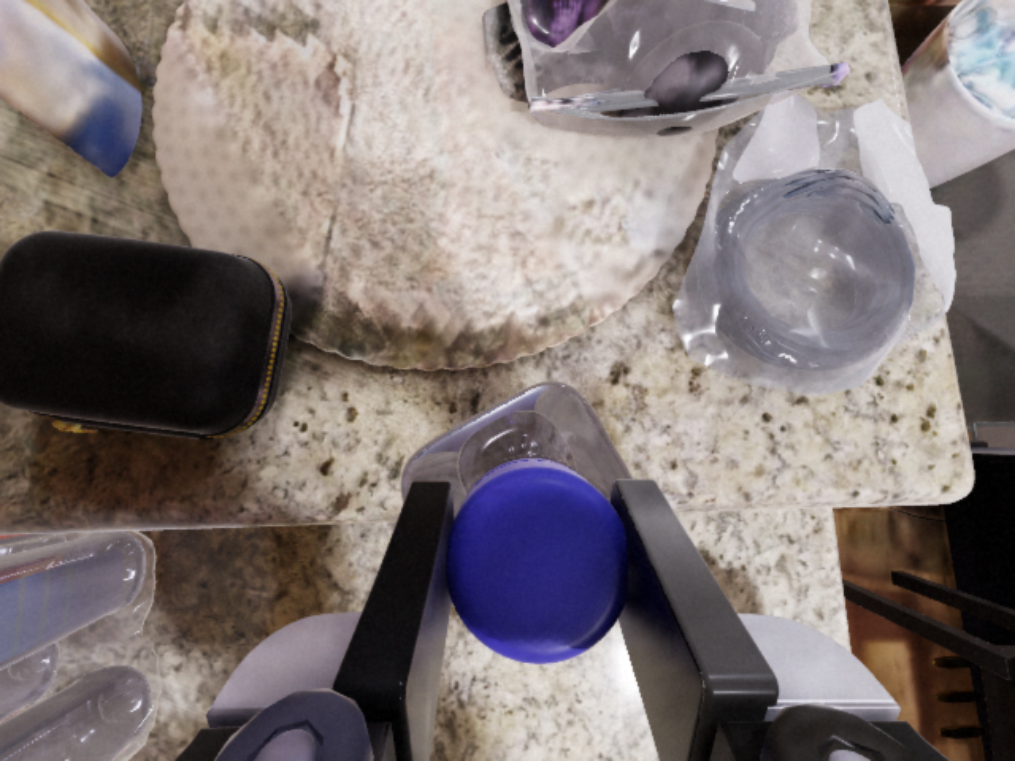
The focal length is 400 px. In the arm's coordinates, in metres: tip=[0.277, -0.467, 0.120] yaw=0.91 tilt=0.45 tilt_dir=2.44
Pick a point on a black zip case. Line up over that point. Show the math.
Black zip case: pixel (164, 341)
Spot straight below the gripper: (520, 488)
Error right in the picture ~ -0.168 m
Error up in the picture ~ 0.061 m
Picture right, in the arm's axes = (cos(yaw), sin(yaw)) = (cos(0.91), sin(0.91)) = (0.614, 0.790)
Picture up, in the arm's axes = (-sin(yaw), cos(yaw)) = (-0.790, 0.614)
Move = error right * picture right + error up * picture up = -0.168 * (0.614, 0.790) + 0.061 * (-0.790, 0.614) = (-0.151, -0.095) m
Goal = tip + move = (0.277, -0.467) + (-0.151, -0.095) = (0.126, -0.562) m
Length of the move = sqrt((-0.151)**2 + (-0.095)**2) = 0.178 m
Lined up to begin with (within 0.02 m)? 0.178 >= 0.02, so no
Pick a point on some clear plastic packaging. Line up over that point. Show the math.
Clear plastic packaging: pixel (774, 292)
Spot straight below the gripper: (520, 488)
Error right in the picture ~ 0.158 m
Error up in the picture ~ 0.100 m
Picture right, in the arm's axes = (cos(yaw), sin(yaw)) = (cos(0.91), sin(0.91)) = (0.614, 0.790)
Picture up, in the arm's axes = (-sin(yaw), cos(yaw)) = (-0.790, 0.614)
Move = error right * picture right + error up * picture up = 0.158 * (0.614, 0.790) + 0.100 * (-0.790, 0.614) = (0.018, 0.186) m
Goal = tip + move = (0.277, -0.467) + (0.018, 0.186) = (0.295, -0.281) m
Length of the move = sqrt(0.018**2 + 0.186**2) = 0.187 m
Lined up to begin with (within 0.02 m)? 0.187 >= 0.02, so no
